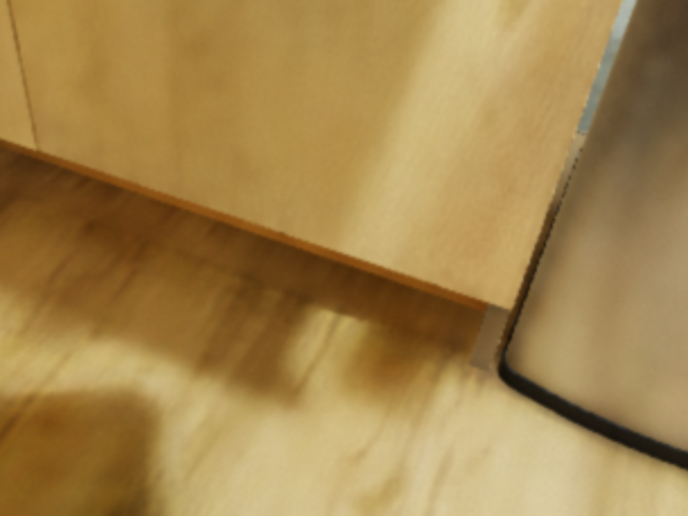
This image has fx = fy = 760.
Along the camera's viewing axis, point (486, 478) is six hundred twenty-four millimetres out.
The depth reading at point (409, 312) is seven hundred fifty-three millimetres.
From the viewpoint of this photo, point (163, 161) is six hundred sixty-eight millimetres away.
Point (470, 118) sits five hundred thirty-four millimetres from the camera.
